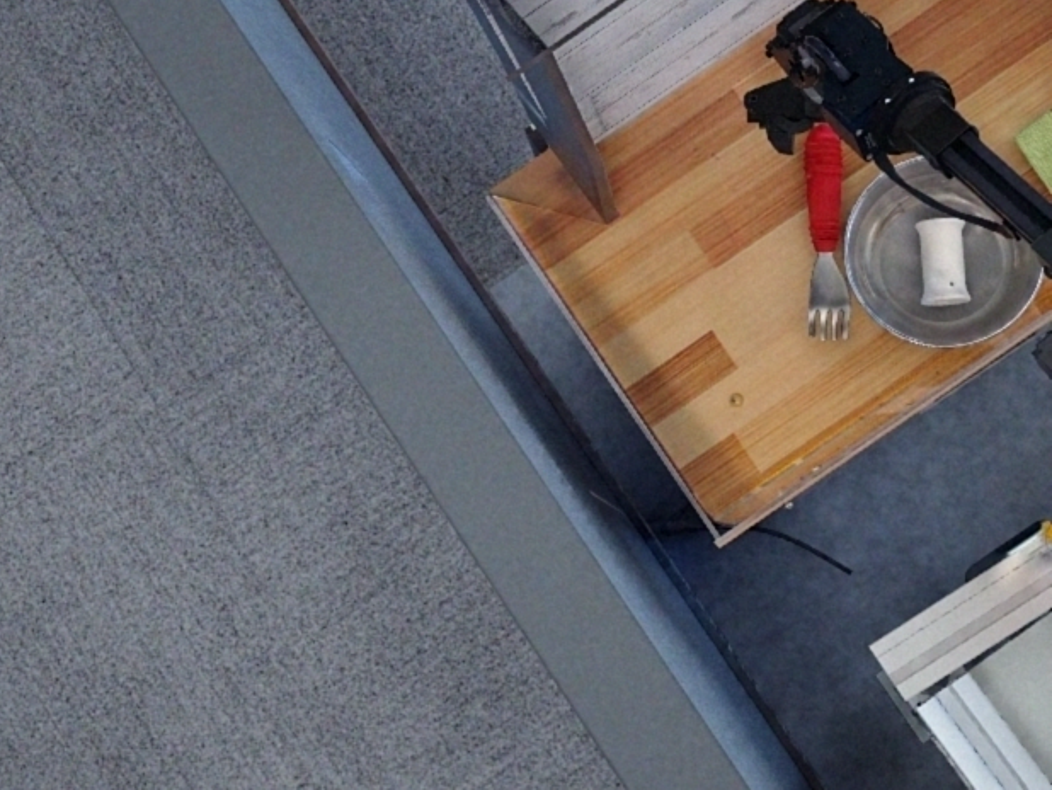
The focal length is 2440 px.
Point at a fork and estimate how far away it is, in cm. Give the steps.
Location: (821, 157)
Opposite edges: (823, 124), (829, 311)
Span in the image = sqrt((829 - 823)^2 + (311 - 124)^2) = 187 px
True span: about 11.8 cm
Distance = focal length * true span / span in the image = 2440 * 11.8 / 187 = 154.0 cm
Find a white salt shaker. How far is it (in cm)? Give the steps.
Location: (935, 268)
Opposite edges: (940, 218), (945, 304)
Span in the image = sqrt((945 - 940)^2 + (304 - 218)^2) = 86 px
True span: about 5.3 cm
Distance = focal length * true span / span in the image = 2440 * 5.3 / 86 = 150.4 cm
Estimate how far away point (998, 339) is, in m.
1.51
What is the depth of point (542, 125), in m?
1.52
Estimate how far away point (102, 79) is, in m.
2.24
